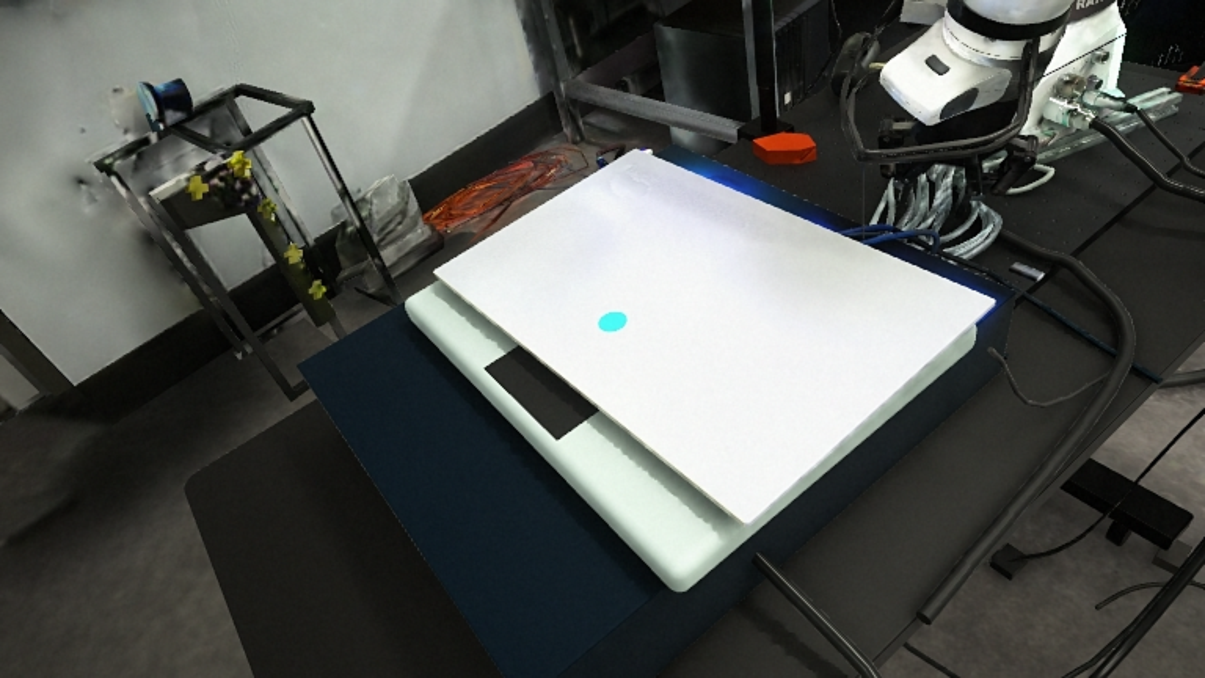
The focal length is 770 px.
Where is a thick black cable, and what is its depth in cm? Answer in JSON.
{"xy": [1133, 151], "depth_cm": 74.2}
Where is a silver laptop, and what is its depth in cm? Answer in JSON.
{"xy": [752, 325], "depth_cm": 57.4}
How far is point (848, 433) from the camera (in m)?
0.49
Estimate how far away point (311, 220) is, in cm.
226.0
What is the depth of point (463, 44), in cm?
238.7
